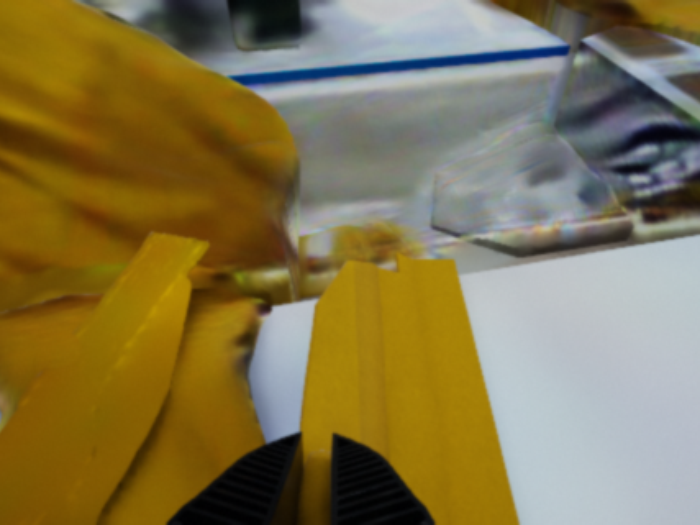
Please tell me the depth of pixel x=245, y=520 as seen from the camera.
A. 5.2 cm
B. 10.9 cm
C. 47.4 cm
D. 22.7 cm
B
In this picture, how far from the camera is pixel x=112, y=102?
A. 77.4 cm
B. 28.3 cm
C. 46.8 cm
C
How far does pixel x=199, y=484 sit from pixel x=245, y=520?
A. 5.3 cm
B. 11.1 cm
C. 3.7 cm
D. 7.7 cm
B
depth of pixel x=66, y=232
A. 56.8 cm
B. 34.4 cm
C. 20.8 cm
B
